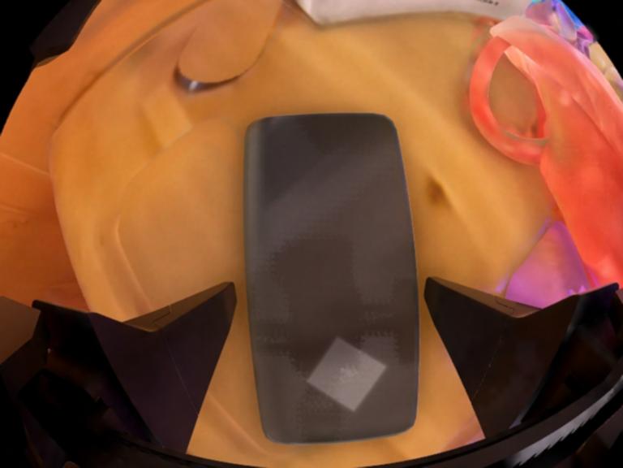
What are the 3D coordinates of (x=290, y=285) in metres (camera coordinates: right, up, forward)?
(-0.009, -0.021, 0.106)

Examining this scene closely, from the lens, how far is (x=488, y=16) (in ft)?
0.444

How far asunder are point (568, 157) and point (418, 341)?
129mm

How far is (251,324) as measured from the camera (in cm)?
10.4

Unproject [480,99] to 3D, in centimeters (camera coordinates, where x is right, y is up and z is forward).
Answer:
(9.6, 7.6, 11.2)

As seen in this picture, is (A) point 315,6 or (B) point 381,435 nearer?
(B) point 381,435

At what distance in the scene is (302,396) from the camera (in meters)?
0.099

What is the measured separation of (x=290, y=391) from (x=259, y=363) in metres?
0.019

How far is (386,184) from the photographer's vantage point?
11.1 centimetres

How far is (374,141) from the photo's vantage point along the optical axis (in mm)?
114

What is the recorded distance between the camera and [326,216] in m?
0.109

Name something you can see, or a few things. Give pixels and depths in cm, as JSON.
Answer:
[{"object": "dark grey phone", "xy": [306, 167], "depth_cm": 11.2}, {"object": "red plastic bag", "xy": [564, 82], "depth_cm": 7.9}]

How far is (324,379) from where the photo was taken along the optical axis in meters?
0.100

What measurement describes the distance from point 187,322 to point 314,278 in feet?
0.177

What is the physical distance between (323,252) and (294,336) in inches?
1.48

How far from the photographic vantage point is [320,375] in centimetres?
10.0

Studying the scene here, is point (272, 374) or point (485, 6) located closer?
point (272, 374)
